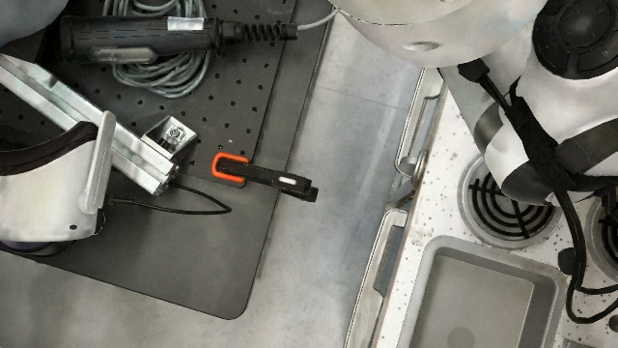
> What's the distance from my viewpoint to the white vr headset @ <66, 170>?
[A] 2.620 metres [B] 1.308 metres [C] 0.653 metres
[C] 0.653 metres
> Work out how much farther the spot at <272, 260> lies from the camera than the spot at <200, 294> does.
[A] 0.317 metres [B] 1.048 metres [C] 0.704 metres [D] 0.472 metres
[C] 0.704 metres
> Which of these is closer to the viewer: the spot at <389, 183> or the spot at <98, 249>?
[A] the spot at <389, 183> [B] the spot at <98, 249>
[B] the spot at <98, 249>
